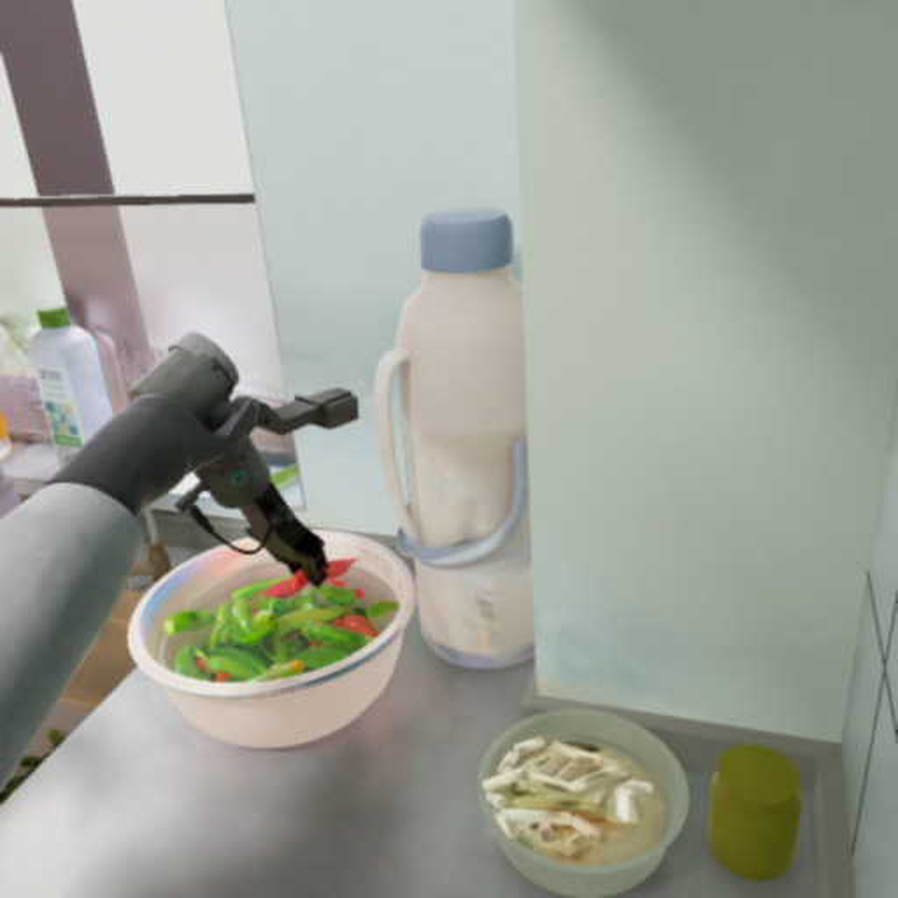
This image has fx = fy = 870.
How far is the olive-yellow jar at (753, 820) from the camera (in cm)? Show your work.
Physical size ~ 9.9 cm
Opposite edges: (749, 880), (760, 745)
Size in pixels = sqrt((760 - 749)**2 + (880 - 745)**2) = 135 px
Distance = focal length * physical size / size in pixels = 870 * 9.9 / 135 = 63.8 cm
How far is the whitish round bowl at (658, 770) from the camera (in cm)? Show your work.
Physical size ~ 16.9 cm
Opposite edges: (493, 743), (664, 854)
Size in pixels = sqrt((664 - 493)**2 + (854 - 743)**2) = 204 px
Distance = focal length * physical size / size in pixels = 870 * 16.9 / 204 = 72.1 cm
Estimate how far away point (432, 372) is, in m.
0.785
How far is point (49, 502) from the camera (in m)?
0.532
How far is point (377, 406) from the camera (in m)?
0.811
